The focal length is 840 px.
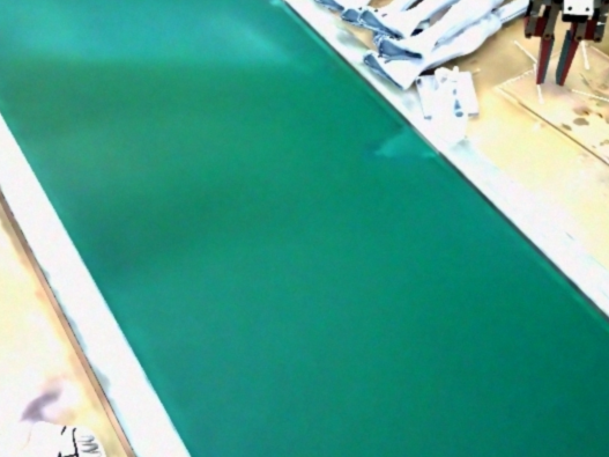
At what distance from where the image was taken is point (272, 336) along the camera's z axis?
76.6cm

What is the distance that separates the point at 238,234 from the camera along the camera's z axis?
84.7cm

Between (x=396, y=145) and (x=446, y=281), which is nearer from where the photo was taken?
(x=446, y=281)

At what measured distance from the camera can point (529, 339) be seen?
0.757 meters

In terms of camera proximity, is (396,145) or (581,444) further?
(396,145)

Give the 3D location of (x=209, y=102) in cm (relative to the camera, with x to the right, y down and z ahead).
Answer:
(-11.1, -14.8, 98.1)

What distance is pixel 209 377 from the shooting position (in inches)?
29.11

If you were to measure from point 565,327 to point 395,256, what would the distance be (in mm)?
168

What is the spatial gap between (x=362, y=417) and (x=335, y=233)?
0.668 feet

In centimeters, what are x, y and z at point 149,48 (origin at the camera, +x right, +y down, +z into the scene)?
(-19.5, -22.8, 105.3)

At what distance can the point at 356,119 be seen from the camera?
953 mm

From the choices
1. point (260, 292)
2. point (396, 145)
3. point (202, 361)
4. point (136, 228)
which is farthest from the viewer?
point (396, 145)

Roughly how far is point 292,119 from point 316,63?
10.5cm

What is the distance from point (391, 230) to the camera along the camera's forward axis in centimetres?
84.4

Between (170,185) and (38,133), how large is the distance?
18.4 centimetres

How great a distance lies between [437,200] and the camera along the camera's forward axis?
2.850ft

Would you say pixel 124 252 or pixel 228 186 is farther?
pixel 228 186

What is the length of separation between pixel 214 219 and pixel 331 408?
0.245 meters

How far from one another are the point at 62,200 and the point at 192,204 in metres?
0.139

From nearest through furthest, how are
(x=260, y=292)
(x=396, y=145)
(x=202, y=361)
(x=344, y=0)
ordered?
(x=202, y=361), (x=260, y=292), (x=396, y=145), (x=344, y=0)

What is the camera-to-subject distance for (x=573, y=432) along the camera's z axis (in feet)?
2.289

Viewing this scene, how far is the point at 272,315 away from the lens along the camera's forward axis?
781 mm

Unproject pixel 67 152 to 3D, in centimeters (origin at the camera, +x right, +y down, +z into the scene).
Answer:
(-26.5, -8.5, 93.3)
